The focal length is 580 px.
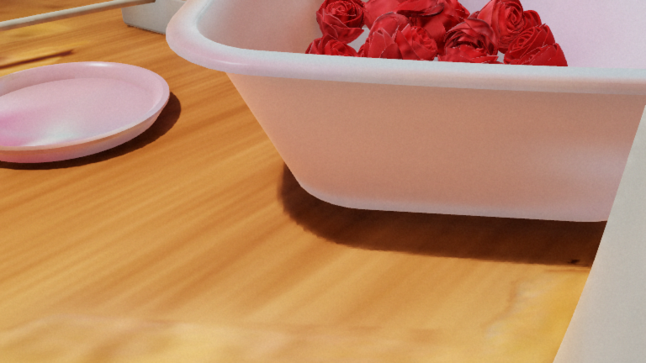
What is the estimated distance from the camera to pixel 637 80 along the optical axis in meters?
0.16

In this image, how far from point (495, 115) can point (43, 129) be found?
212 millimetres

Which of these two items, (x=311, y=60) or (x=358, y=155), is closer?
(x=311, y=60)

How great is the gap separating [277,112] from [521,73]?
7.9 cm

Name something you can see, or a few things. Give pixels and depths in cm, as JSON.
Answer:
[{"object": "round pink dish", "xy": [79, 113], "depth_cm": 29.7}, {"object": "white cable", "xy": [59, 14], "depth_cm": 35.1}]

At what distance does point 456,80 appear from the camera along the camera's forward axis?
165 mm

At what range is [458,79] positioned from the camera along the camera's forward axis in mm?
165

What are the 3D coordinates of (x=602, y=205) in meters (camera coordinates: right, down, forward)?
(0.102, 0.009, 0.212)

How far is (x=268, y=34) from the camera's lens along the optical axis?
0.28 meters

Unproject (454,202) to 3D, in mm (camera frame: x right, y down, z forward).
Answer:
(49, 8, 217)

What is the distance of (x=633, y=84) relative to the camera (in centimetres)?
16.2

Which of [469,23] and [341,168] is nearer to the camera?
[341,168]

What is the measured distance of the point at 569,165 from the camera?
0.654 ft

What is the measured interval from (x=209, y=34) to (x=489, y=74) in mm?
102

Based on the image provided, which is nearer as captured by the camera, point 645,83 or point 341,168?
point 645,83

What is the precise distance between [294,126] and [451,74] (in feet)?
0.19

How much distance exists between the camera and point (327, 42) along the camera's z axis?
1.026 feet

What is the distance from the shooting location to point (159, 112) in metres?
0.28
